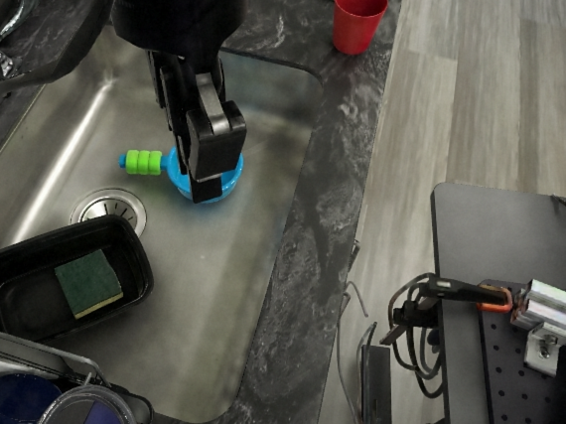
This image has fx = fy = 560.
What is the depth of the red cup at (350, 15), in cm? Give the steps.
True span: about 7.1 cm
Edges: (333, 7), (377, 28)
Apparent span = sqrt((377 - 333)^2 + (28 - 7)^2) = 49 px
Depth = focal length * true span / apparent span = 560 * 7.1 / 49 = 81.1 cm
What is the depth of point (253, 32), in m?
0.880
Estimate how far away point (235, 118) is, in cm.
29.3
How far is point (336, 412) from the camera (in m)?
1.399
